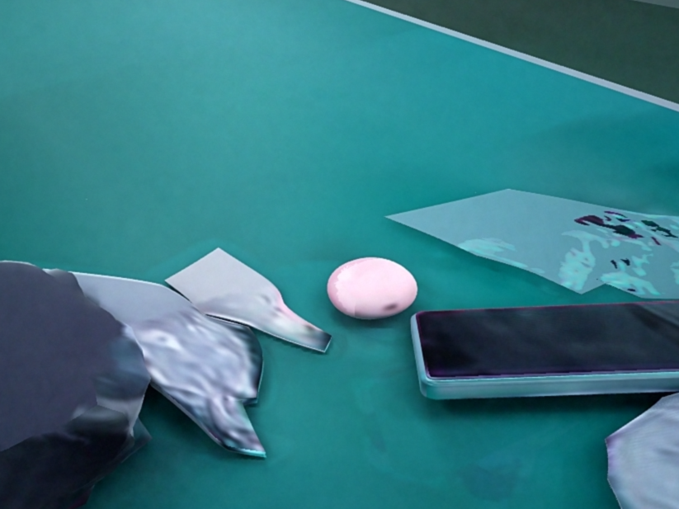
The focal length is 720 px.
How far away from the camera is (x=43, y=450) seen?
30.3 centimetres

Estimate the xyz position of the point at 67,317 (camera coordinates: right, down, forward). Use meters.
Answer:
(-0.141, 0.033, 0.369)

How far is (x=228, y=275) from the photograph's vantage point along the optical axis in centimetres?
45.3

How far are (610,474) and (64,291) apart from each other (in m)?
0.29

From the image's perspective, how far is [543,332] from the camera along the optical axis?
37.4 centimetres

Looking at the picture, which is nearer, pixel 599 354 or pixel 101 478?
pixel 101 478

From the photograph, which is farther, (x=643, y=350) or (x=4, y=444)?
(x=643, y=350)

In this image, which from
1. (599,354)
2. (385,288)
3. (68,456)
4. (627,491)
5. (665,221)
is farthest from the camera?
(665,221)

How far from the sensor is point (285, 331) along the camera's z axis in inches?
16.11

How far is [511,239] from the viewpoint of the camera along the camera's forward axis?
0.46m

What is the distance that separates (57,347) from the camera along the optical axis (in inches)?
13.80

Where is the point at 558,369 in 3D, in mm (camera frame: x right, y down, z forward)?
(104, 55, 340)

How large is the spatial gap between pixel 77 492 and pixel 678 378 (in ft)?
0.92

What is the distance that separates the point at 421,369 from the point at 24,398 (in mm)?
184

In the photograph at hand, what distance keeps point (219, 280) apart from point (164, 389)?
0.368 feet

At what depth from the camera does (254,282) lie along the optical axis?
443 mm

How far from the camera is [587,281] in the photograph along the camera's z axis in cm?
42.8
